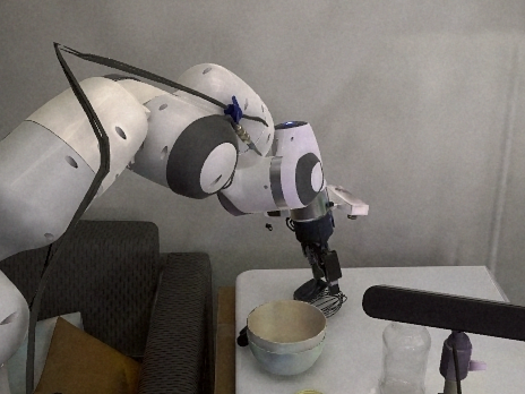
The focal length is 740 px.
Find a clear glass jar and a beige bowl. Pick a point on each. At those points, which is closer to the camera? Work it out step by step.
Clear glass jar: pixel (397, 391), depth ~ 130.2 cm
Beige bowl: pixel (283, 319), depth ~ 144.7 cm
Comparison: 130.2 < 144.7
Answer: clear glass jar
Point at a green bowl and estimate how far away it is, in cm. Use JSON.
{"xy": [303, 359], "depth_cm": 134.1}
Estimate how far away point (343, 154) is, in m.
1.845
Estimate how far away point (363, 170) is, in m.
1.873
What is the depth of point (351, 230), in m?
1.951
